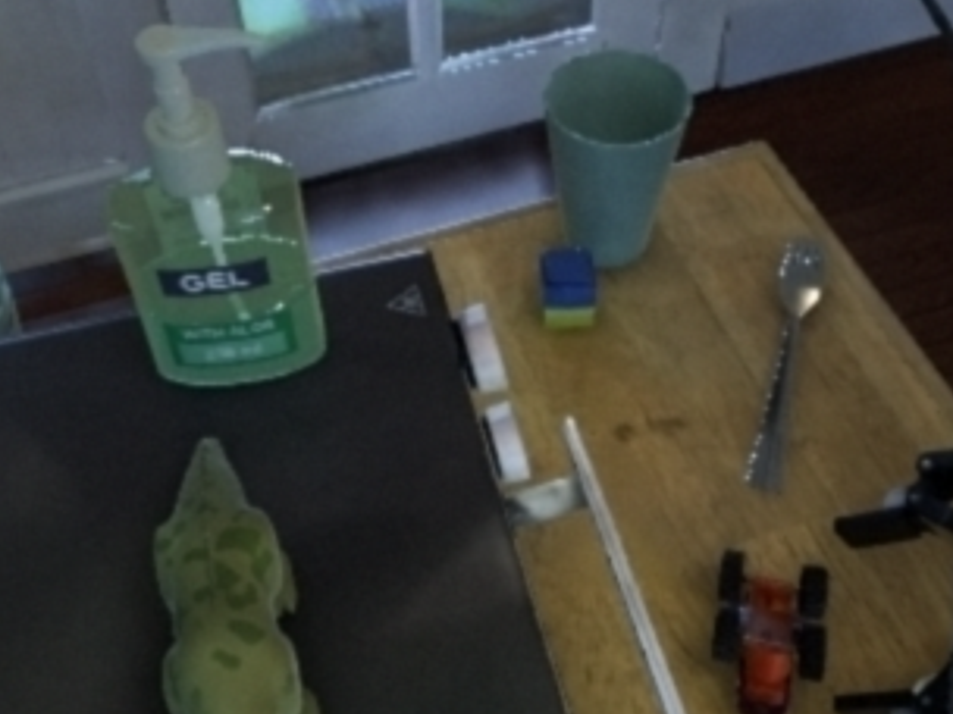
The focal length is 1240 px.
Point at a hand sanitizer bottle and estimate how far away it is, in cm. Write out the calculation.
Position in the image: (199, 286)
Opposite edges: (131, 284), (309, 253)
Size in the image = sqrt((309 - 131)^2 + (284 - 253)^2) = 181 px
Actual size: about 6.9 cm
Distance = focal length * actual size / size in the image = 1240 * 6.9 / 181 = 47.3 cm
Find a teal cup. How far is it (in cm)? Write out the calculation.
Position in the image: (609, 180)
Opposite edges: (549, 135), (667, 175)
Size in the image = sqrt((667 - 549)^2 + (175 - 135)^2) = 125 px
Actual size: about 7.8 cm
Distance = focal length * actual size / size in the image = 1240 * 7.8 / 125 = 77.4 cm
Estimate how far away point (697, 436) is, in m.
0.734
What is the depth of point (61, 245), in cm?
207.9
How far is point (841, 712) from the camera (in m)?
0.560
